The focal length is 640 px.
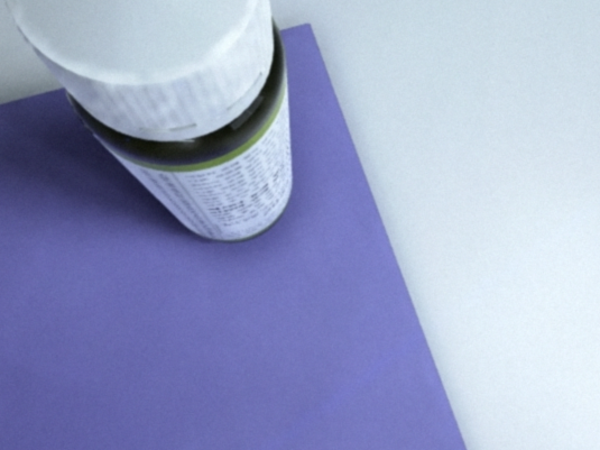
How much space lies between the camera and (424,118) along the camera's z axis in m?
0.138

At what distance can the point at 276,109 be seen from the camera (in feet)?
0.242

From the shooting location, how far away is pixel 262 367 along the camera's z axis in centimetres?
12.6

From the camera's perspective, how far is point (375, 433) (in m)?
0.124

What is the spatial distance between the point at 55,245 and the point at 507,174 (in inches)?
3.64

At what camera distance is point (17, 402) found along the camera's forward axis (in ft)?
0.413

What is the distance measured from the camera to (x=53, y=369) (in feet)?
0.416

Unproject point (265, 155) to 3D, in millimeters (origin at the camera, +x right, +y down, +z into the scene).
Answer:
(-4, -9, 82)

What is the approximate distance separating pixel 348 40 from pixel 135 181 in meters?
0.054

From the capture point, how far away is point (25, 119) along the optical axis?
0.134 meters

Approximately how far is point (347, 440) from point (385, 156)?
2.29 inches

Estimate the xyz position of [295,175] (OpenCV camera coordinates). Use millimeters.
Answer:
(0, -10, 133)

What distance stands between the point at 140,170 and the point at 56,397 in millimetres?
67

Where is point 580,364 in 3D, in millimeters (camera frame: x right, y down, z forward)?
(59, 30, 128)

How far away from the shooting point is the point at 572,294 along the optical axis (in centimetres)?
13.1

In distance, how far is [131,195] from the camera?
13.2cm
